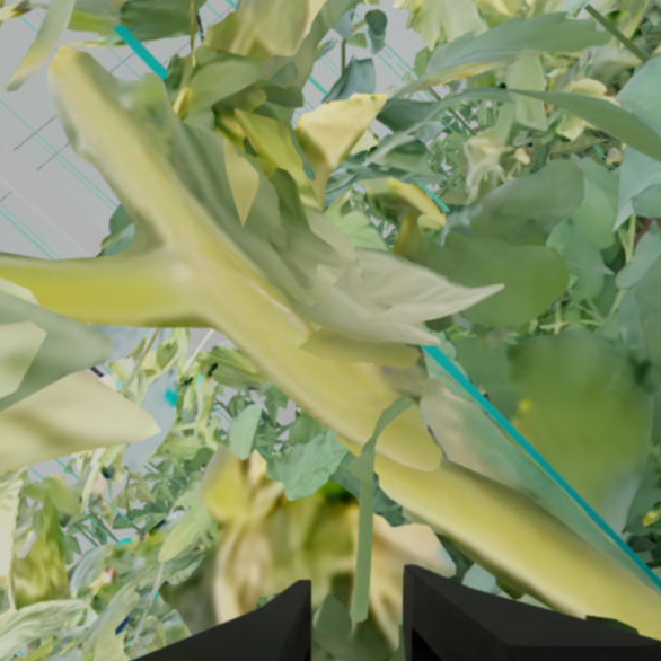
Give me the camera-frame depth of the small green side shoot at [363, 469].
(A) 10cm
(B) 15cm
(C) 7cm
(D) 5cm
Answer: B
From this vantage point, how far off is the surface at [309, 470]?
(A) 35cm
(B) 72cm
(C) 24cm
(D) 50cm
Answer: D
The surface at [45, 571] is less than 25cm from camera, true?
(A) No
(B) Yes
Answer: A
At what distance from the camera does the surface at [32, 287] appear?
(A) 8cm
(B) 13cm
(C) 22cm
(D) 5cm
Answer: B
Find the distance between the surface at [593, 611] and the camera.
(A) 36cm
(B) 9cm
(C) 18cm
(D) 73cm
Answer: C
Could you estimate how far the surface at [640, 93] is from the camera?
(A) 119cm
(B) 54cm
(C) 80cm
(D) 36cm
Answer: D
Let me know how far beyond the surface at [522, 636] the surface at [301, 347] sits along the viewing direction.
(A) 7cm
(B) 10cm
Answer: A
